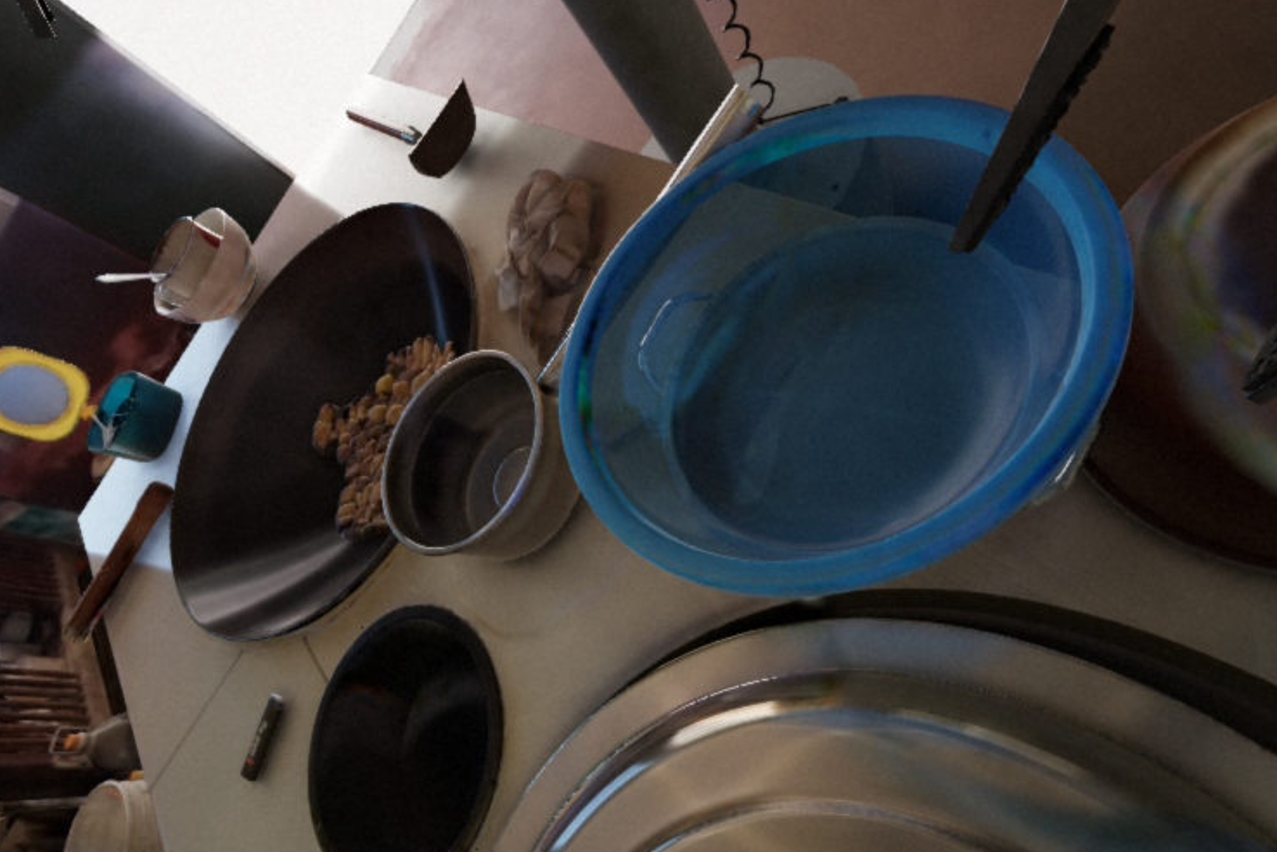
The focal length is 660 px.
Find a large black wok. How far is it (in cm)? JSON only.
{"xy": [232, 480], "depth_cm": 96.4}
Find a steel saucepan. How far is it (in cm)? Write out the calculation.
Position in the image: (485, 487)
Edge pixels: (474, 351), (483, 559)
Span in the image = sqrt((483 - 474)^2 + (559 - 351)^2) = 208 px
Physical span ≈ 17.3 cm
Distance = focal length * physical span / span in the image = 660 * 17.3 / 208 = 54.9 cm
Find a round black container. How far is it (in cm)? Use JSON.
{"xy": [405, 769], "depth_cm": 69.2}
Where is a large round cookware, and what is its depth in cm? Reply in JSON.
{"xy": [995, 603], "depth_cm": 36.5}
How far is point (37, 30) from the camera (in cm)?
97.3
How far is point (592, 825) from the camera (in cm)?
40.4
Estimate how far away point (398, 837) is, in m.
0.63
